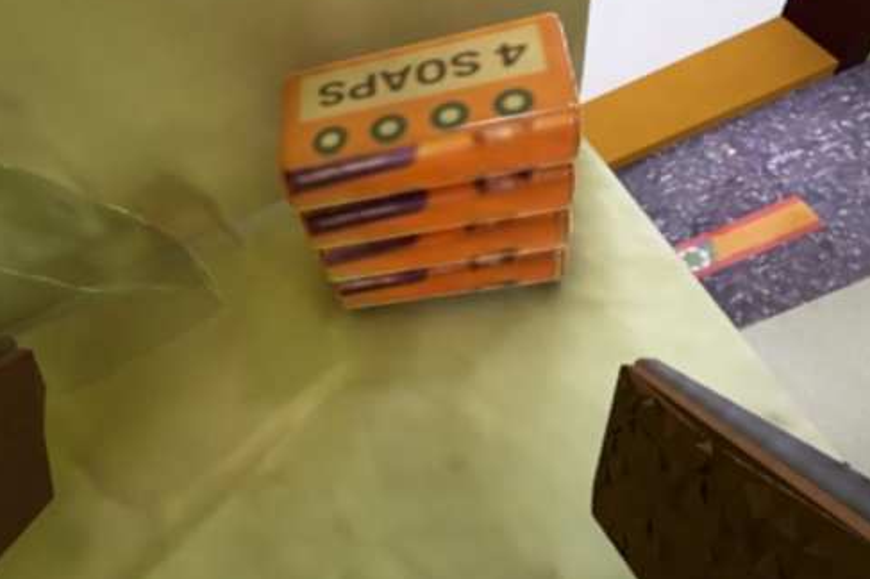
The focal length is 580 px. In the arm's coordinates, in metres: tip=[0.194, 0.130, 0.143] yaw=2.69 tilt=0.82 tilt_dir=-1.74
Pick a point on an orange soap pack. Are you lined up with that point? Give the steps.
Orange soap pack: pixel (449, 168)
Going straight down, the gripper lands at: (411, 527)
Error right in the picture ≈ 0.019 m
Error up in the picture ≈ 0.070 m
Picture right, in the arm's axes = (cos(yaw), sin(yaw)) = (cos(2.69), sin(2.69)) = (-0.900, 0.436)
Picture up, in the arm's axes = (-sin(yaw), cos(yaw)) = (-0.436, -0.900)
Move = error right × picture right + error up × picture up = 0.019 × (-0.900, 0.436) + 0.070 × (-0.436, -0.900) = (-0.048, -0.055) m
New position = tip + move = (0.194, 0.130) + (-0.048, -0.055) = (0.146, 0.075) m
Distance to move = √((-0.048)² + (-0.055)²) = 0.073 m
Lined up (within 0.02 m)? 0.073 ≥ 0.02, so no
